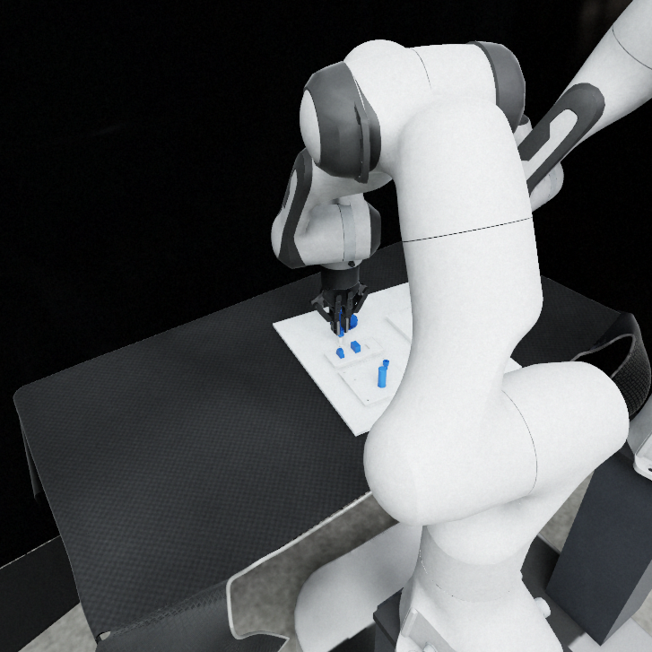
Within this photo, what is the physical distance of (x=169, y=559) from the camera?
784mm

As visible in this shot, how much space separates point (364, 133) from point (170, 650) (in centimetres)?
66.5

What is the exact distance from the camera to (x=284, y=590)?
5.095 feet

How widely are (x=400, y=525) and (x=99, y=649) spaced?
84.8 cm

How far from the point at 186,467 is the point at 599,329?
0.91 metres

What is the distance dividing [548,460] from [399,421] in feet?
0.43

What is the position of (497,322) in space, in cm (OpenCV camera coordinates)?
(13.6, -0.3, 43.5)

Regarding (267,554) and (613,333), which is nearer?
(267,554)

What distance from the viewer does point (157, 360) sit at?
1.15 m

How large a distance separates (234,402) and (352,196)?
0.44 metres

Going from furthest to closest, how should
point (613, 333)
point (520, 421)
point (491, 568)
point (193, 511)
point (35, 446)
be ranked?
point (613, 333), point (35, 446), point (193, 511), point (491, 568), point (520, 421)

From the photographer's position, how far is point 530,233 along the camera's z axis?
17.53 inches

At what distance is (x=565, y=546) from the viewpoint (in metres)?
1.12

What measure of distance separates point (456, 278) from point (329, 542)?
1.43 meters

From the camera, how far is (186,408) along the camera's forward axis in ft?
3.40

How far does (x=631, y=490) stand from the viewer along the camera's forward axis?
3.066ft

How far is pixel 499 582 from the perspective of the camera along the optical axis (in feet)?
1.83

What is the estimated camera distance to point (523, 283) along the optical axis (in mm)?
438

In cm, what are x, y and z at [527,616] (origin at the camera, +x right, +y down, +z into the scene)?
(22.4, 32.3, 60.6)

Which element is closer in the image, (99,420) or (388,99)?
(388,99)

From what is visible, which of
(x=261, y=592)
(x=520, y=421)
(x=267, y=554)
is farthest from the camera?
(x=261, y=592)

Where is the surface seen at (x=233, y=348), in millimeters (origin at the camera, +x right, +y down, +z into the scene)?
(-201, 49, 1184)

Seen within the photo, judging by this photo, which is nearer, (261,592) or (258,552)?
(258,552)
